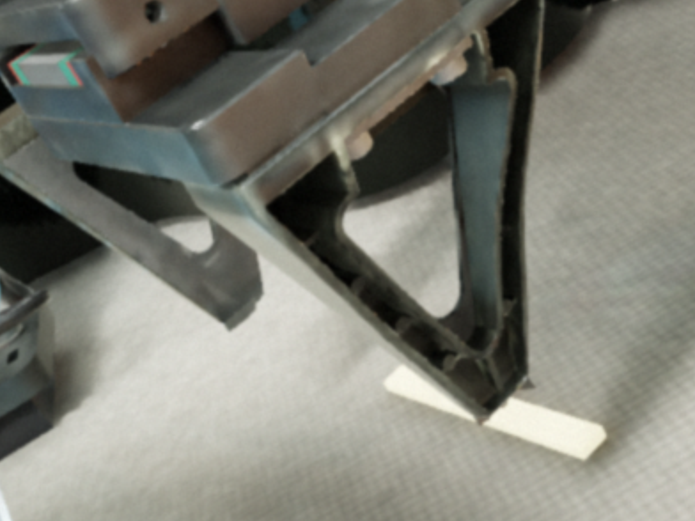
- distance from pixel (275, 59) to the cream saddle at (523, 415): 13.0cm
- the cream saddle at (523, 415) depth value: 25.9cm
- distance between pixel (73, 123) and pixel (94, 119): 1.1cm
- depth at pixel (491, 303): 20.1cm
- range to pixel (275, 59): 15.6cm
